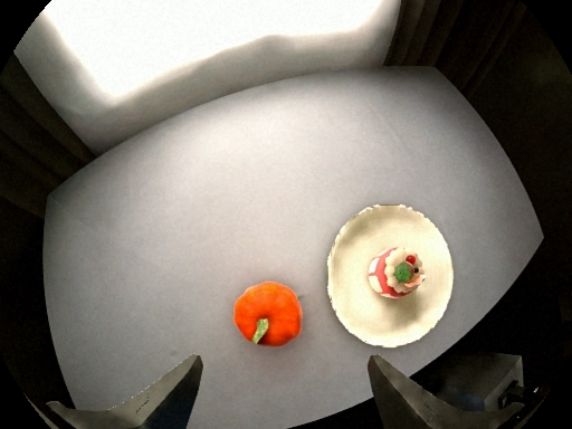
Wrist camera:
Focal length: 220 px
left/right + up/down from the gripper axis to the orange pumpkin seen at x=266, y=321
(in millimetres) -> To line the gripper up with the orange pumpkin seen at x=266, y=321 in its own frame, it should move 20 millimetres to the left and 55 millimetres down.
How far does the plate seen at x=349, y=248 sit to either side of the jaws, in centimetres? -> That's 8.7 centimetres to the right.
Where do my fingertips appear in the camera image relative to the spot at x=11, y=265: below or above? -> In the camera image, the fingertips are below the spot at x=11, y=265.
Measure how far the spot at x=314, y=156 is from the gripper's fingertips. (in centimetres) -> approx 31.1 centimetres
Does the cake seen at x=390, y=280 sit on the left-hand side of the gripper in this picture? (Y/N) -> N.
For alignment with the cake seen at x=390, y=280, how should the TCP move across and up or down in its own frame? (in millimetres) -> Go 122 millimetres to the right and 27 millimetres down.
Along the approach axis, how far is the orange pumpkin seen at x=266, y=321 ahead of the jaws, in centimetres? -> The orange pumpkin seen at x=266, y=321: 10.8 centimetres.
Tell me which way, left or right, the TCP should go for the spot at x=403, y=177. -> The answer is right.
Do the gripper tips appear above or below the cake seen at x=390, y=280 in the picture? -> In the picture, the gripper tips are below the cake seen at x=390, y=280.
